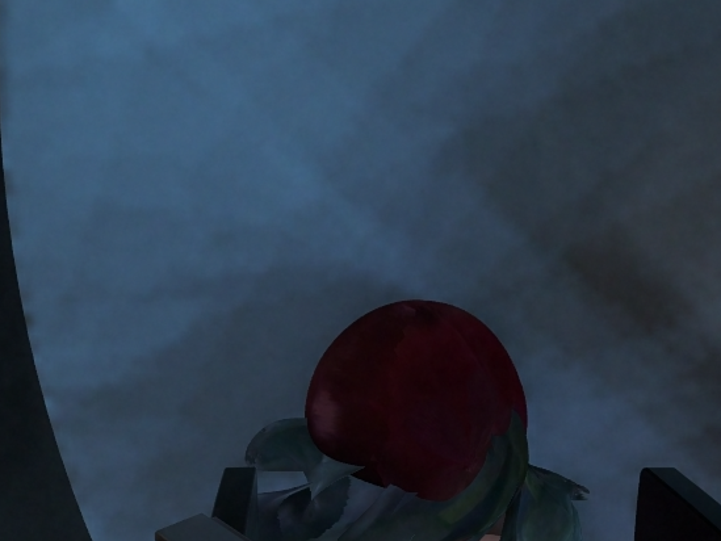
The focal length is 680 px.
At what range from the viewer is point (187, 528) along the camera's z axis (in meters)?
0.102

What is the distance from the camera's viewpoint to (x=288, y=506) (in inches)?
7.82

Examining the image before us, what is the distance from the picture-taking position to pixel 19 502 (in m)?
1.025

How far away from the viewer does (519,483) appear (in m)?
0.222

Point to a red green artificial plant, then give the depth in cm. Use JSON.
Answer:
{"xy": [385, 520], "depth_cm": 19.8}

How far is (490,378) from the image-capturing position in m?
0.215

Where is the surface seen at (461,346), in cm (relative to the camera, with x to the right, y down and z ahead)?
(3.1, 2.4, 21.4)

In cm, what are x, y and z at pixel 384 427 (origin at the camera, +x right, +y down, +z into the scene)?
(0.6, 4.7, 20.0)

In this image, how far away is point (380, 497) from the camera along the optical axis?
0.199 meters

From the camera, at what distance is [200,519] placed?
105 mm

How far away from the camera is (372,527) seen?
19.6 centimetres
